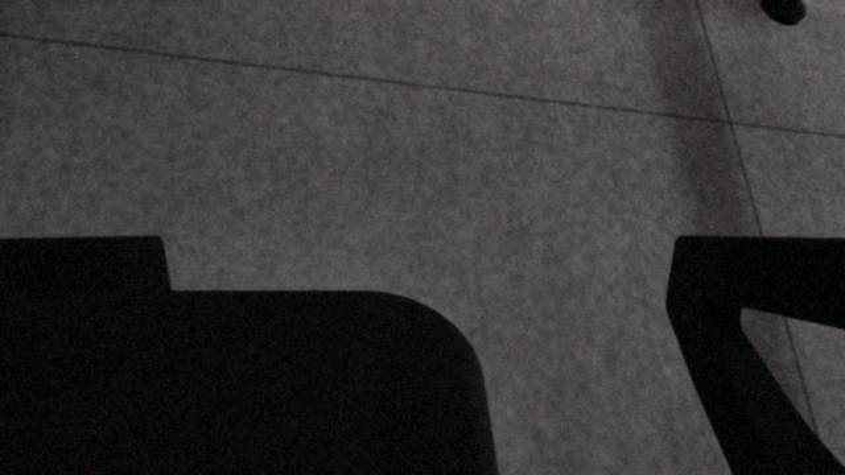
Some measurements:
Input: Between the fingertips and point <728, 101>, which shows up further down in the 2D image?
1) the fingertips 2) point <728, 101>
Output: 1) the fingertips
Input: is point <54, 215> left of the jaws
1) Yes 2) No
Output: 1) Yes
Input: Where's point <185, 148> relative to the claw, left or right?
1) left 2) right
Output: 1) left
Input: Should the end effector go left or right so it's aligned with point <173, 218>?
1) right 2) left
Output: 2) left
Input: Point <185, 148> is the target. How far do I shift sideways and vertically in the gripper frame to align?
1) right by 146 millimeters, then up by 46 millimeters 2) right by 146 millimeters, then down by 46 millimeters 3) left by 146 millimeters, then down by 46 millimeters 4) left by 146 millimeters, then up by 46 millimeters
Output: 3) left by 146 millimeters, then down by 46 millimeters
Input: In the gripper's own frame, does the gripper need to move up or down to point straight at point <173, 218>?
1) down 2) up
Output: 1) down
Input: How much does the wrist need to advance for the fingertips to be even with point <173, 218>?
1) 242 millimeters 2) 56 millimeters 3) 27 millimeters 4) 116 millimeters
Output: 1) 242 millimeters
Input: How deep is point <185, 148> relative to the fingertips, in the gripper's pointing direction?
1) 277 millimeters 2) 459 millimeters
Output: 1) 277 millimeters
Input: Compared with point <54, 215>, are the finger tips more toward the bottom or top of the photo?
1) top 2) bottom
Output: 2) bottom
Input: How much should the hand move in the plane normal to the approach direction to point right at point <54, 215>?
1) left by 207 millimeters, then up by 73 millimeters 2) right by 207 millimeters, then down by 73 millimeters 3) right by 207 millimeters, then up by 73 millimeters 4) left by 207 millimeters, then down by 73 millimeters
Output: 4) left by 207 millimeters, then down by 73 millimeters
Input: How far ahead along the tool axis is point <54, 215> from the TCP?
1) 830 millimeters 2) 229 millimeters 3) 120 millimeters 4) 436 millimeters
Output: 2) 229 millimeters
